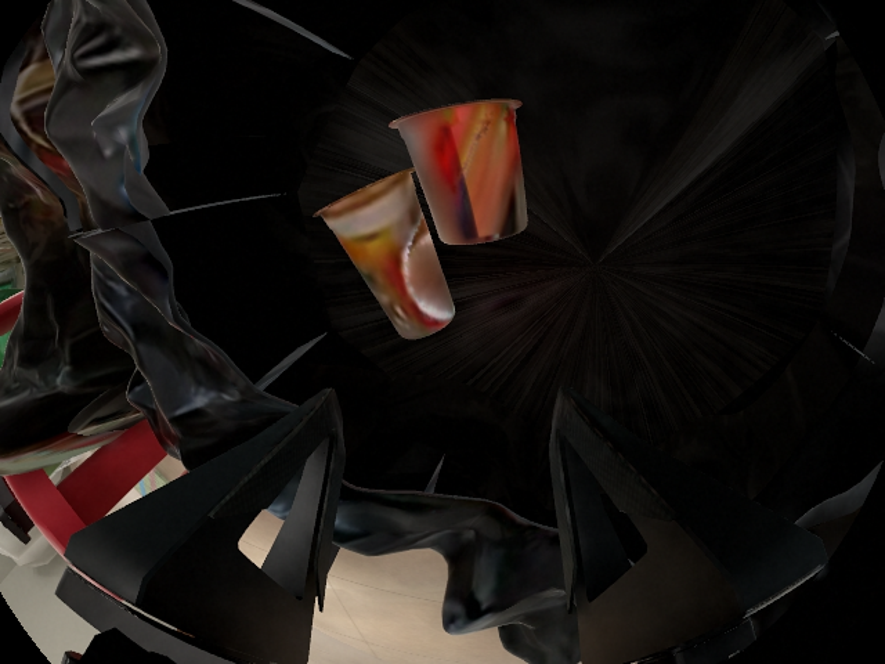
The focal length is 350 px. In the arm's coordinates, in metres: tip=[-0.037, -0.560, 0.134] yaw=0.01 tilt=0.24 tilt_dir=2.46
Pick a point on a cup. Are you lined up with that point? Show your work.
Cup: pixel (390, 259)
Spot straight below the gripper: (483, 290)
Offset right in the image ≈ -0.040 m
Offset up in the image ≈ 0.027 m
Image right, in the arm's axes = (cos(yaw), sin(yaw)) = (cos(0.01), sin(0.01)) = (1.000, 0.010)
Image up, in the arm's axes = (-sin(yaw), cos(yaw)) = (-0.010, 1.000)
Move = offset right * image right + offset up * image up = -0.040 * (1.000, 0.010) + 0.027 * (-0.010, 1.000) = (-0.040, 0.027) m
Goal = tip + move = (-0.037, -0.560) + (-0.040, 0.027) = (-0.077, -0.533) m
Distance to move = sqrt((-0.040)^2 + 0.027^2) = 0.048 m
Lined up (within 0.02 m)? 0.048 >= 0.02, so no
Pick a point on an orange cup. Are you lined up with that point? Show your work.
Orange cup: pixel (450, 169)
Spot straight below the gripper: (483, 290)
Offset right in the image ≈ -0.009 m
Offset up in the image ≈ 0.067 m
Image right, in the arm's axes = (cos(yaw), sin(yaw)) = (cos(0.01), sin(0.01)) = (1.000, 0.010)
Image up, in the arm's axes = (-sin(yaw), cos(yaw)) = (-0.010, 1.000)
Move = offset right * image right + offset up * image up = -0.009 * (1.000, 0.010) + 0.067 * (-0.010, 1.000) = (-0.010, 0.067) m
Goal = tip + move = (-0.037, -0.560) + (-0.010, 0.067) = (-0.047, -0.493) m
Distance to move = sqrt((-0.010)^2 + 0.067^2) = 0.068 m
Lined up (within 0.02 m)? 0.068 >= 0.02, so no
